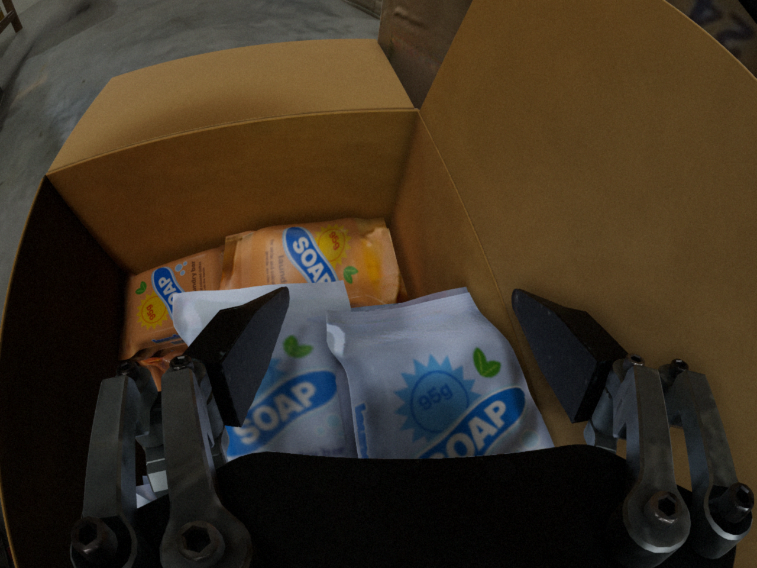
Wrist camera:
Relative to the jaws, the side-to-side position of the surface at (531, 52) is 5.1 centimeters right.
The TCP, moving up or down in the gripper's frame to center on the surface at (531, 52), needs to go 9.6 centimeters up.
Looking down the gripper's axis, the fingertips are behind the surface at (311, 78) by 11.8 centimeters.
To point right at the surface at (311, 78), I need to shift 5.6 centimeters left and 10.4 centimeters up.
